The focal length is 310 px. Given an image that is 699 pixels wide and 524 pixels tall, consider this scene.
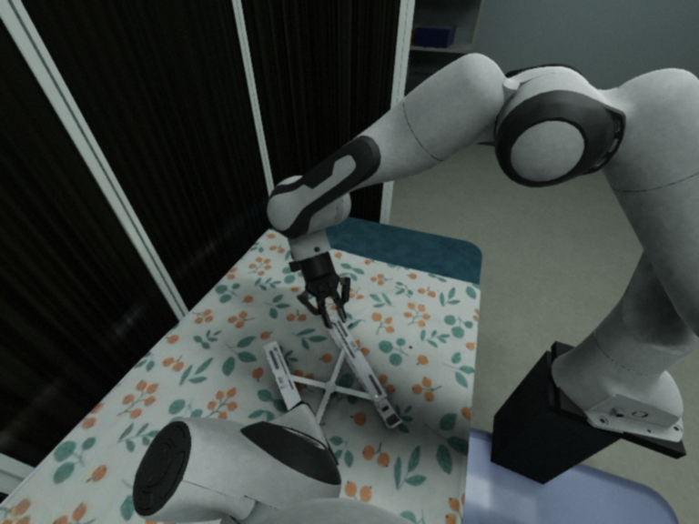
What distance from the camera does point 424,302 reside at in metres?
0.840

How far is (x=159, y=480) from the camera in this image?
10.23 inches

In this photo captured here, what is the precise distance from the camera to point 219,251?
1311mm

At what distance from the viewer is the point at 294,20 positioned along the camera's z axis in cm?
110.7

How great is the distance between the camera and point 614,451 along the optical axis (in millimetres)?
1229

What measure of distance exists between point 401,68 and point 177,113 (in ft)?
2.918

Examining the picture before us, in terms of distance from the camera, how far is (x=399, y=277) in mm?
909

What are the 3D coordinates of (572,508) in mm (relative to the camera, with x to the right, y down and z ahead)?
(592, 657, 819)

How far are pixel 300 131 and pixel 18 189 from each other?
38.05 inches

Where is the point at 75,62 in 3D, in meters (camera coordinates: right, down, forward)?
(-0.622, -0.454, 0.700)

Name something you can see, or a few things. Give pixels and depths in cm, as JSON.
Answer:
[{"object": "white stand", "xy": [393, 419], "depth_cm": 60.8}]

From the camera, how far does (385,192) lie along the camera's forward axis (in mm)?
1668

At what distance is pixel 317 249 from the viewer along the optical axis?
661 mm

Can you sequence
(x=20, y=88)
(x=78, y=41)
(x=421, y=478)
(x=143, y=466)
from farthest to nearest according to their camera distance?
(x=78, y=41), (x=20, y=88), (x=421, y=478), (x=143, y=466)

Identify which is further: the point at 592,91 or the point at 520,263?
the point at 520,263

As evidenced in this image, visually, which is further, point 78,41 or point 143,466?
point 78,41

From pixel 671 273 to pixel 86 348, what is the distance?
4.103 ft

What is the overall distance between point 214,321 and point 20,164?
20.33 inches
